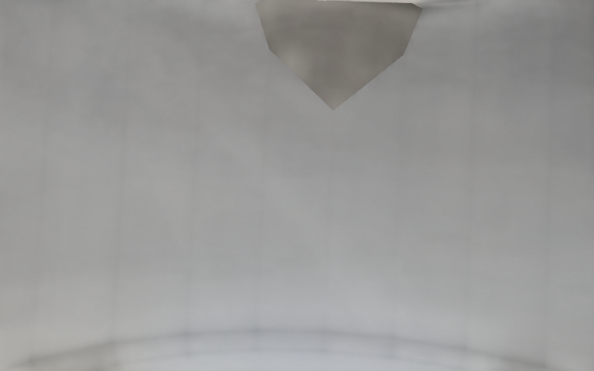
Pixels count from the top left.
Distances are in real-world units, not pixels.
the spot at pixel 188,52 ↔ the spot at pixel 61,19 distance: 0.029 m
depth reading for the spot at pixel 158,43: 0.123 m
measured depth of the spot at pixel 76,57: 0.110 m
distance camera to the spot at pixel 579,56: 0.111 m
